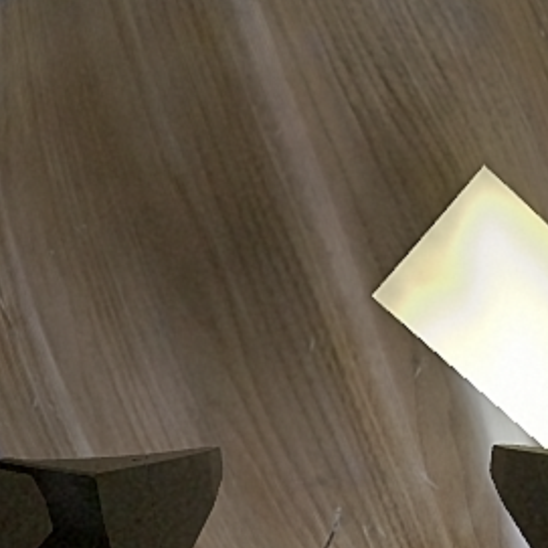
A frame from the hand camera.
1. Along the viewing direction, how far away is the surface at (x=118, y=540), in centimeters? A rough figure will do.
About 9 centimeters from the camera.
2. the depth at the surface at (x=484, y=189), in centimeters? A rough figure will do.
Somewhere near 22 centimeters.
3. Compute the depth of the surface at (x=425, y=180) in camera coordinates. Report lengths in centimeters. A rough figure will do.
Close to 22 centimeters.
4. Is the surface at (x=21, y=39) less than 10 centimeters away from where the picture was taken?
Nope
